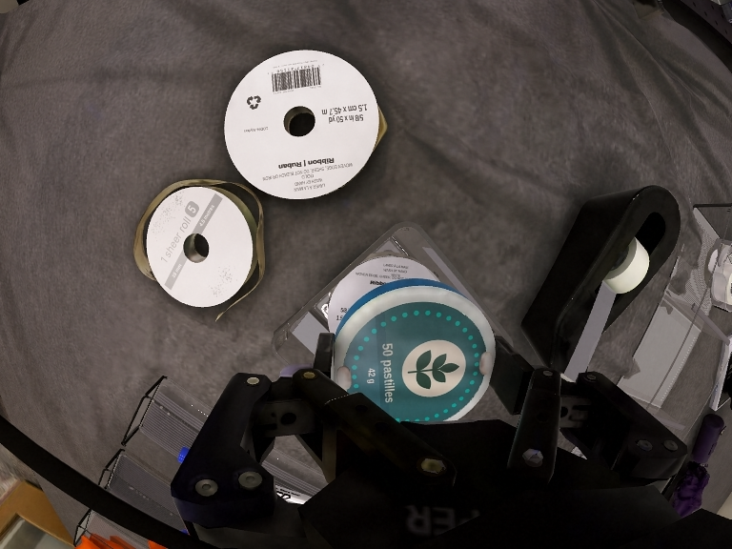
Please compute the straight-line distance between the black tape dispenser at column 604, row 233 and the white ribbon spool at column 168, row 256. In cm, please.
30
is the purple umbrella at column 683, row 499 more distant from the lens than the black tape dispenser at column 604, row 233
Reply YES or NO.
YES.
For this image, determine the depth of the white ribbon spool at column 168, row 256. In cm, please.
22
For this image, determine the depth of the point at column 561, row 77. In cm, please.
21
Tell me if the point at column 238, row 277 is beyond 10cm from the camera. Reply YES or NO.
YES.
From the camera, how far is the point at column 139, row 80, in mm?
203
